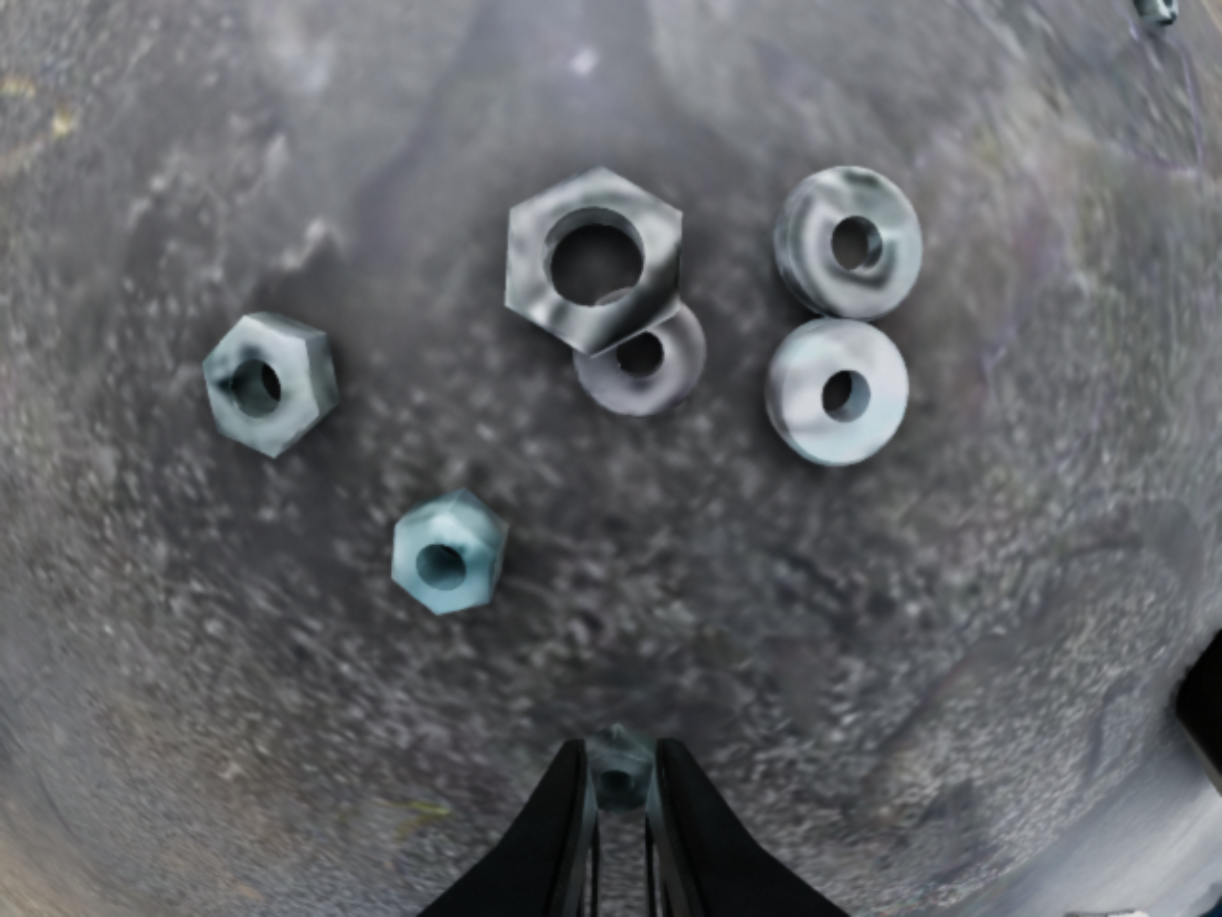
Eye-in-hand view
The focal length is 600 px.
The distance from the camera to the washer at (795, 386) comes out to 0.08 m.
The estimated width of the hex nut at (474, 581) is 0.02 m.
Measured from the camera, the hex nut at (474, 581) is 0.09 m away.
